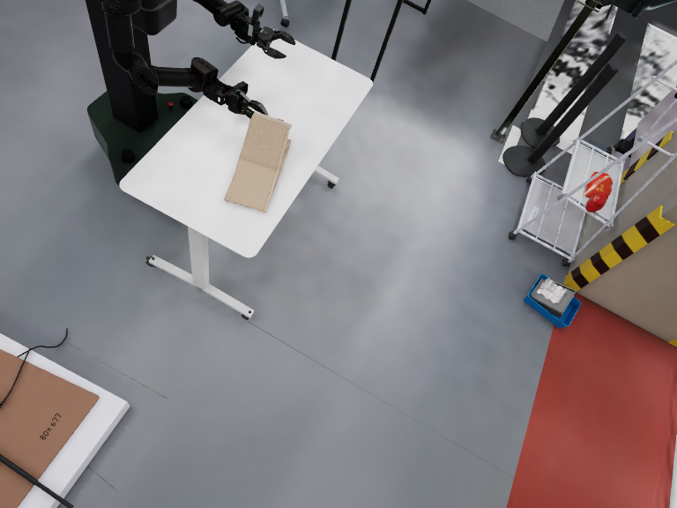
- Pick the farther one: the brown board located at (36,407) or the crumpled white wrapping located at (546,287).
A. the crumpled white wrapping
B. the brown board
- A
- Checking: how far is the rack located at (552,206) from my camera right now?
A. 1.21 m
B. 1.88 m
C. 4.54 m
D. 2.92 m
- D
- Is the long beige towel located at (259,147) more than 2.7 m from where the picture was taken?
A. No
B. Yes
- A
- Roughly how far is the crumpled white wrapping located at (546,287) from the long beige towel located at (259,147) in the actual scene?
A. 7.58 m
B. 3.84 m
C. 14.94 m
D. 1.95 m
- D
